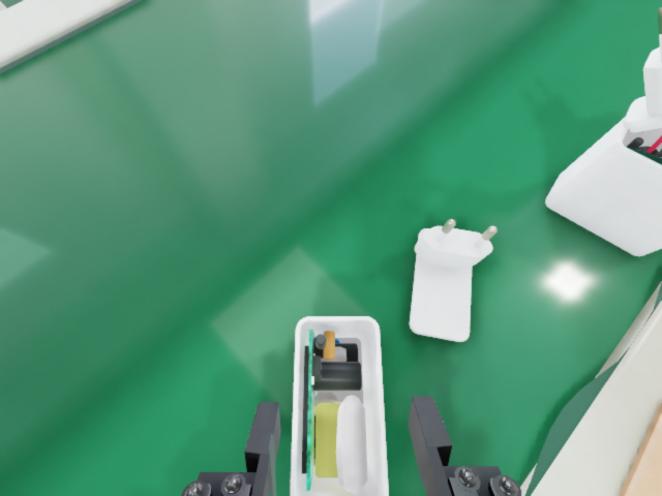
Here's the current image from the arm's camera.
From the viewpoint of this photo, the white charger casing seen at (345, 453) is 10.7 cm away.
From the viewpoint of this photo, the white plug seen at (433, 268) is 17.9 cm away.
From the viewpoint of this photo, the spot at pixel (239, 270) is 18.5 cm away.
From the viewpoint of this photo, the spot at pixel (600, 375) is 16.1 cm away.
